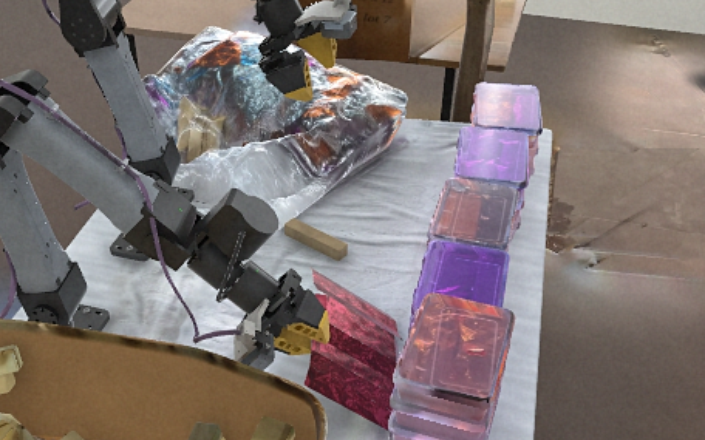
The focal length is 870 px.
nearer item, the surface at (194, 226) vs the surface at (96, 70) - The surface at (194, 226).
nearer item, the surface at (64, 204) vs the surface at (353, 147) - The surface at (353, 147).
nearer item, the surface at (241, 102) vs the surface at (688, 309) - The surface at (241, 102).
